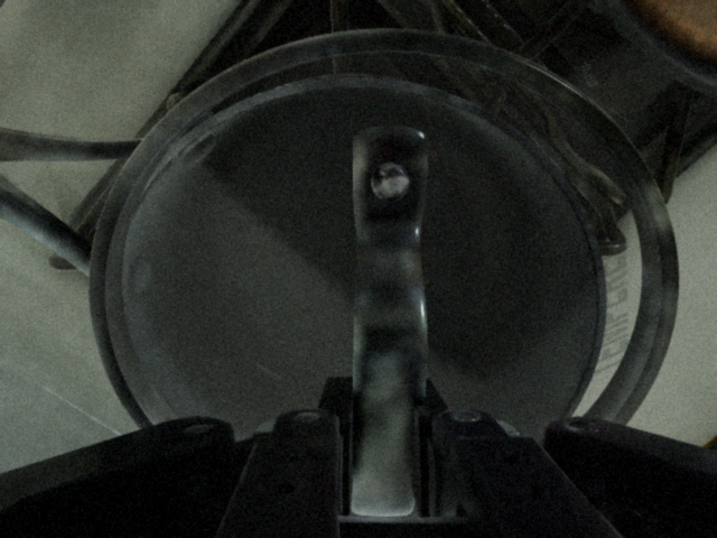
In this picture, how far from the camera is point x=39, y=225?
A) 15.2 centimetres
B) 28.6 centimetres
A
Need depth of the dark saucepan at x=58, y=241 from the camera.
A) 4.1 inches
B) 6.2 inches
B
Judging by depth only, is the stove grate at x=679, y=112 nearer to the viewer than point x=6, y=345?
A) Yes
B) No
A
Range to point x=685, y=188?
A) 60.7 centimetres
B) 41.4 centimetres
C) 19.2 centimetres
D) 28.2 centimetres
D
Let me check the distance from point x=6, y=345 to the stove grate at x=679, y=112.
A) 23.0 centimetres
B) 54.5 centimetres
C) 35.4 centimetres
C
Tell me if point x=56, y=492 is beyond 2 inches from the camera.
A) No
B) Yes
B
